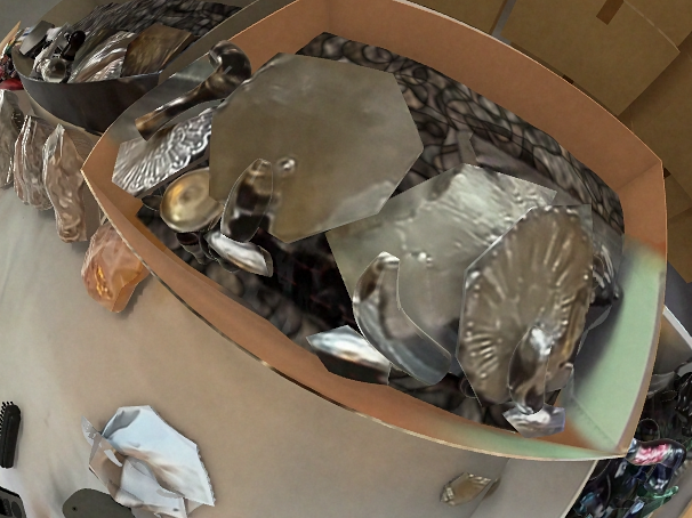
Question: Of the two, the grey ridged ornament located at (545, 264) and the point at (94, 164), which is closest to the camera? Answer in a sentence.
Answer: The grey ridged ornament located at (545, 264) is nearer.

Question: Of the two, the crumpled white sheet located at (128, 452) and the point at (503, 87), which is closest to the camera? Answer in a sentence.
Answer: The crumpled white sheet located at (128, 452) is nearer.

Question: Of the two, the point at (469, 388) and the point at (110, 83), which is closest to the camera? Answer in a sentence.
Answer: The point at (469, 388) is nearer.

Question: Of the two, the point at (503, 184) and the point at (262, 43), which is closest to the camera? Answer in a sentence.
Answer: The point at (503, 184) is nearer.

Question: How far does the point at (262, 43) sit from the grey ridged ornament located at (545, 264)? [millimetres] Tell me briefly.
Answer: ~234 mm

